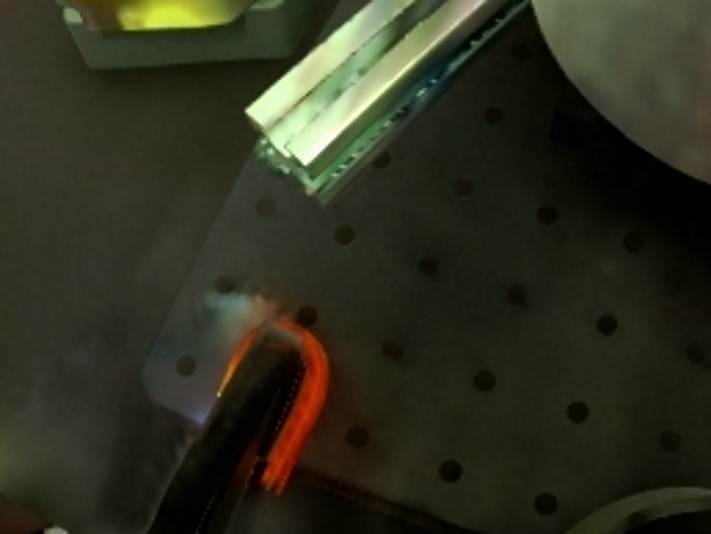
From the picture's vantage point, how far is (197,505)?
7.30 inches

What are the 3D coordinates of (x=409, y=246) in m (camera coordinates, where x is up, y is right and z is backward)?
(0.006, 0.015, -0.230)

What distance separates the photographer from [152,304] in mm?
248

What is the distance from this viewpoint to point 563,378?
0.211 m

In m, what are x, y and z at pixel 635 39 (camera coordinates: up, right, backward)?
(0.052, 0.062, -0.176)

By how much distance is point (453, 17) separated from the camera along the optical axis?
0.226 m

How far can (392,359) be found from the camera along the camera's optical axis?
0.219 meters

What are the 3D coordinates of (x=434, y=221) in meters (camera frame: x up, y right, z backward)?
(0.013, 0.022, -0.232)

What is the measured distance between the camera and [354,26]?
0.748 ft

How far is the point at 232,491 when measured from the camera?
0.635 ft

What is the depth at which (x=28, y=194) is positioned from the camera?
10.55 inches

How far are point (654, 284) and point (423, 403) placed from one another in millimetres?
71

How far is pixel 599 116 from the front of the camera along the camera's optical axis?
0.198m
